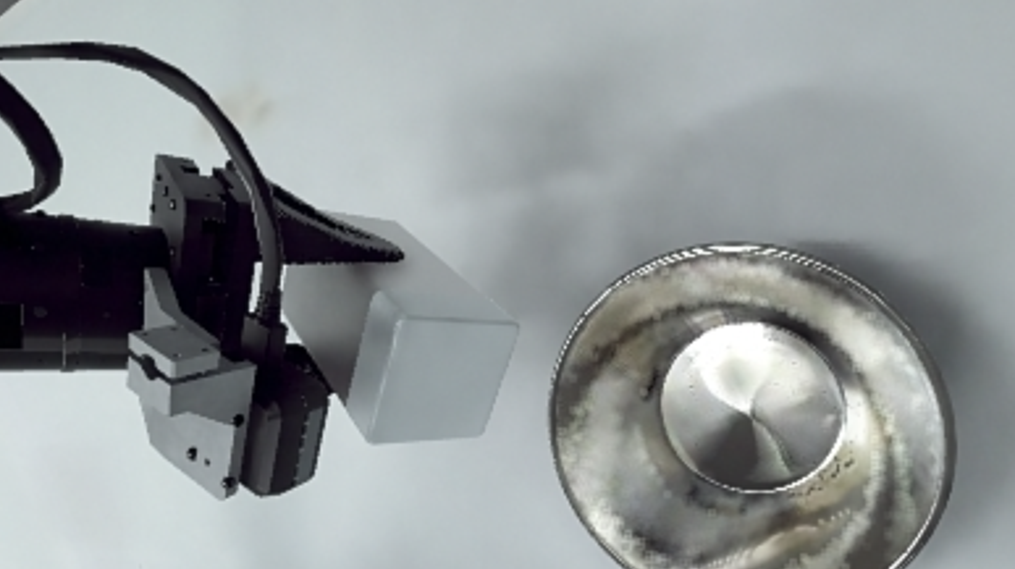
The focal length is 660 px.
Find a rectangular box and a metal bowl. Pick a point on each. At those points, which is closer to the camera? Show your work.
Rectangular box: pixel (415, 376), depth ≈ 26.3 cm
Metal bowl: pixel (691, 462), depth ≈ 36.4 cm
Depths: 26.3 < 36.4
Closer: rectangular box
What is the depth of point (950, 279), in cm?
29.0
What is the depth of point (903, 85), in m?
0.29
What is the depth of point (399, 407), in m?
0.27
